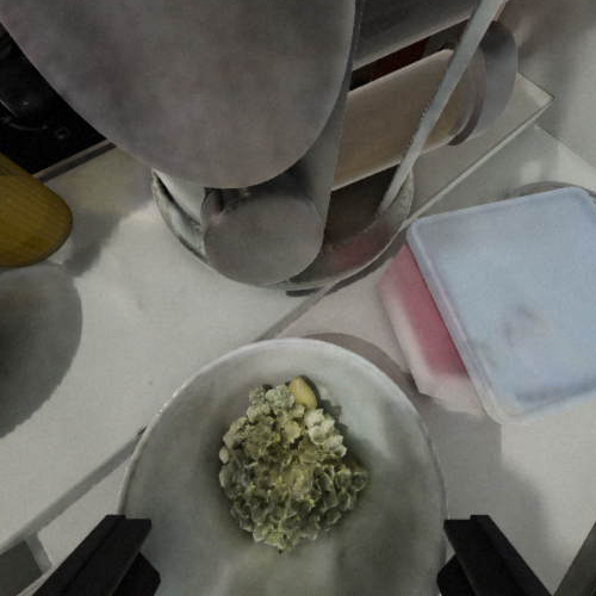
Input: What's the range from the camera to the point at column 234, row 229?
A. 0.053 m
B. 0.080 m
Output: B. 0.080 m
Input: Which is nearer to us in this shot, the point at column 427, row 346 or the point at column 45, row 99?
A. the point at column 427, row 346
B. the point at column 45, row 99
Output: A. the point at column 427, row 346
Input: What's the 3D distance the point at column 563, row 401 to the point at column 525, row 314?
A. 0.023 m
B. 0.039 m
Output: B. 0.039 m
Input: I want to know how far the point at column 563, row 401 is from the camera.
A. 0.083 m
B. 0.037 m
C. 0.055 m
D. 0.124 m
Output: A. 0.083 m
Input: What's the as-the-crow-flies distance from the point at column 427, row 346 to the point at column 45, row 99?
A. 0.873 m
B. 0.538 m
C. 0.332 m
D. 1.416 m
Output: C. 0.332 m
